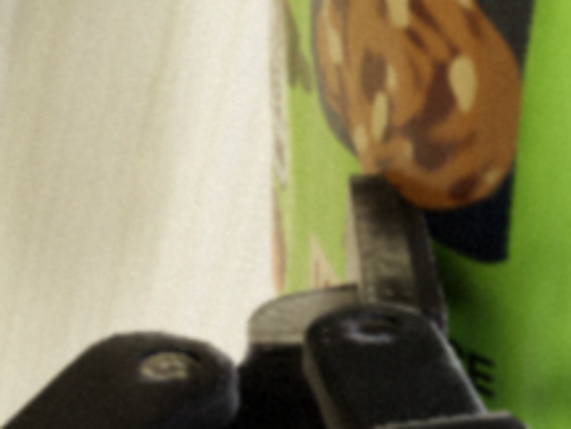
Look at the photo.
[request] What's the distance between the spot at pixel (177,190) and the spot at pixel (377,259) in cm? Roughly is fine.
[reply] 18 centimeters.
[request] Does the spot at pixel (556,351) appear deeper in the image than the spot at pixel (40,85)? Write 1 for yes and 0 for no.
[reply] 0
[request] How far from the camera would you say the spot at pixel (359,98) is in cm? Roughly is fine.
[reply] 17 centimeters.
[request] How much deeper does the spot at pixel (177,190) sit in the image than the spot at pixel (377,259) in cm? Roughly is fine.
[reply] 18 centimeters.
[request] Taking 30 centimeters as the threshold, is the spot at pixel (256,135) beyond it from the camera? Write 1 for yes and 0 for no.
[reply] 1
[request] How far into the scene is the spot at pixel (277,175), counting from the camera in cm? Roughly is fine.
[reply] 23 centimeters.
[request] Please compute the straight-line distance between the spot at pixel (256,135) and the spot at pixel (359,98). Answer in cm. Roughly is fine.
[reply] 19 centimeters.
[request] So how far is the spot at pixel (556,351) from the spot at pixel (277,175) in cm? Roughly is fine.
[reply] 9 centimeters.
